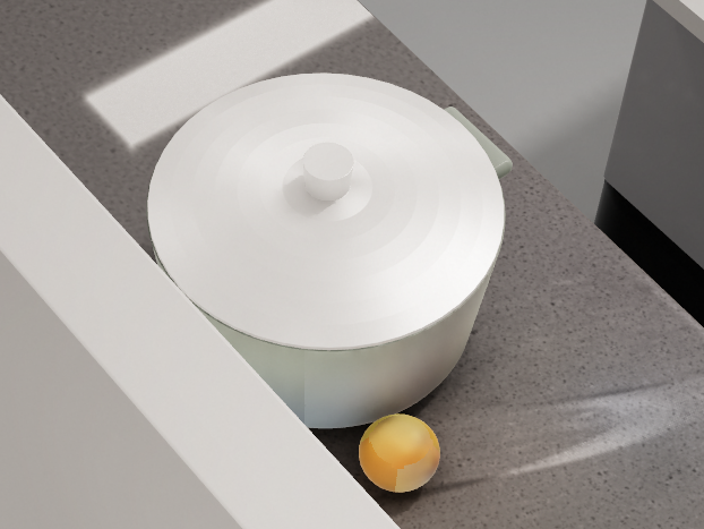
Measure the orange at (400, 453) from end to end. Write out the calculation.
True size ~ 5.9 cm
Edge pixels: (359, 453), (440, 453)
Size in pixels = 440 - 359 = 81 px
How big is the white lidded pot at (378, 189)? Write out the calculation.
True size ~ 25.5 cm
Edge pixels: (148, 211), (503, 211)
Size in pixels = 503 - 148 = 355 px
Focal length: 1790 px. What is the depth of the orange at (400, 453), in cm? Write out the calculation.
Depth = focal length * true size / size in pixels = 1790 * 5.9 / 81 = 130.4 cm
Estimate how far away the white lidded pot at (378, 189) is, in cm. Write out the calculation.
Depth = focal length * true size / size in pixels = 1790 * 25.5 / 355 = 128.6 cm
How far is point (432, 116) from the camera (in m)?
1.34
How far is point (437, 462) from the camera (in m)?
1.31
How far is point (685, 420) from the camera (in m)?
1.37
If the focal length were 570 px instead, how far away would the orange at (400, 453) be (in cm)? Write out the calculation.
Depth = focal length * true size / size in pixels = 570 * 5.9 / 81 = 41.5 cm
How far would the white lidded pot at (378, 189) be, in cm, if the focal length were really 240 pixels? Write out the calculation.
Depth = focal length * true size / size in pixels = 240 * 25.5 / 355 = 17.2 cm
